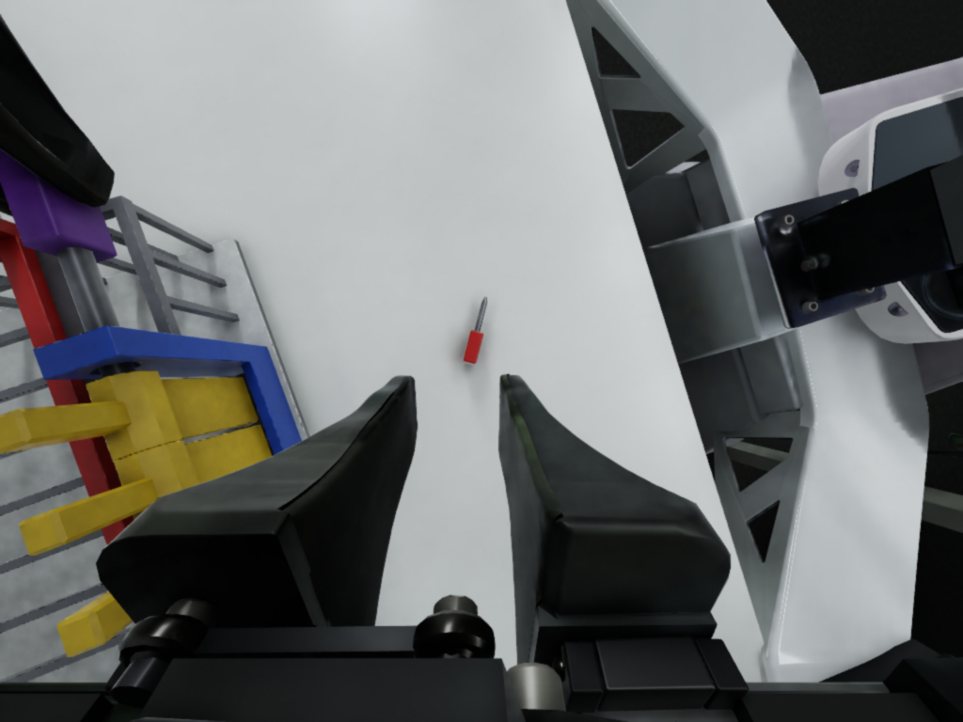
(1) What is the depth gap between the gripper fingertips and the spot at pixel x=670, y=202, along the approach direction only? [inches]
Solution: 12.2
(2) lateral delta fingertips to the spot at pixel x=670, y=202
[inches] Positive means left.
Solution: -8.3
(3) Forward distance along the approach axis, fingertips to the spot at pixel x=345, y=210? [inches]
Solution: 5.3
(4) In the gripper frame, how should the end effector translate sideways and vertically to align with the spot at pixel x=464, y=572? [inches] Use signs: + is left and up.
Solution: 0.1, -5.8
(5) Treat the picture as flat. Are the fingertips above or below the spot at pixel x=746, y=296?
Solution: below
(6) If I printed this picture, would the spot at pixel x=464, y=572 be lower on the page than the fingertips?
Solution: yes
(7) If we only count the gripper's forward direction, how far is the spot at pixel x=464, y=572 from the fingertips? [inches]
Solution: 1.4
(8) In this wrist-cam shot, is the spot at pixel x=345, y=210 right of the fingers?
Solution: no
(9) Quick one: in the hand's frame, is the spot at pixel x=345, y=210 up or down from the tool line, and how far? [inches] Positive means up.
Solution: 2.0
